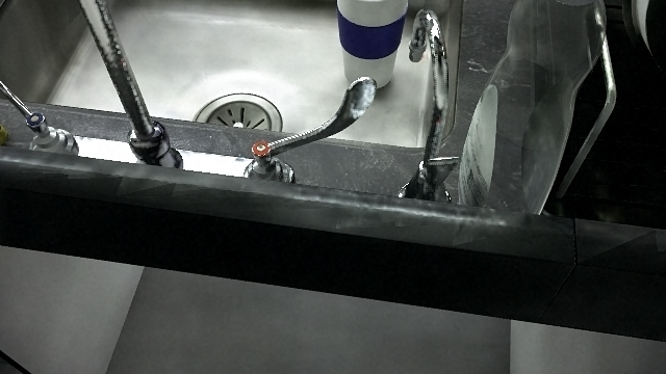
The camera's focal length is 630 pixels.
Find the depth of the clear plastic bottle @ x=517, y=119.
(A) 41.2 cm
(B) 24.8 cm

A

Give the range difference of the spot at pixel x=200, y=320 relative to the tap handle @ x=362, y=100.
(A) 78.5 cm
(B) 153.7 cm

A

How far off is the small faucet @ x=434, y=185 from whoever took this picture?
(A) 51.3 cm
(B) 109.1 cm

A

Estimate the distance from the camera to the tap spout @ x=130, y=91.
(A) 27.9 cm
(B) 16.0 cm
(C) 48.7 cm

C

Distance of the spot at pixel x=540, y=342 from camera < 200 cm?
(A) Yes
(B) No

A

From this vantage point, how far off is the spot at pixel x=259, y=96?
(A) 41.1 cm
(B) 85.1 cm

B

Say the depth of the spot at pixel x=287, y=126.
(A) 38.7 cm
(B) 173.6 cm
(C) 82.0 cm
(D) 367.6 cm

C

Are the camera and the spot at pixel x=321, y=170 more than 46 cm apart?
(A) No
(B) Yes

B

